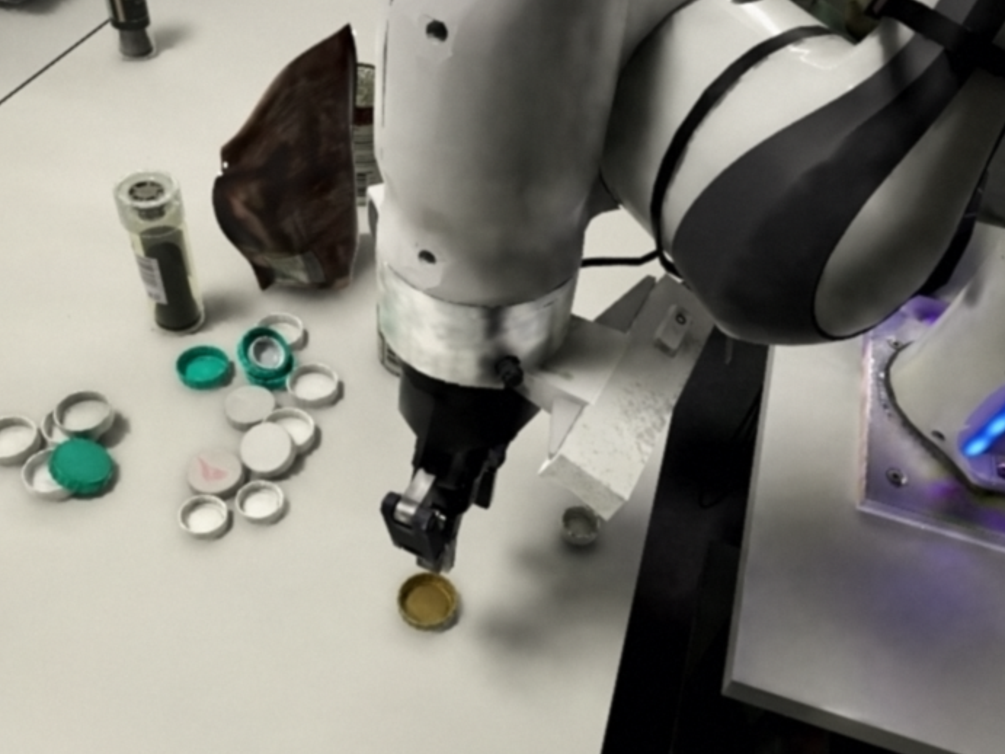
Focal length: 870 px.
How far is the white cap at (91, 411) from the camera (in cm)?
61.5
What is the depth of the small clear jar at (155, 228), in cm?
70.0
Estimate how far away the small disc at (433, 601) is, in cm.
60.9
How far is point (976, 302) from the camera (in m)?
0.634
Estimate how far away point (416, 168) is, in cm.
30.7
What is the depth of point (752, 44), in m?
0.294
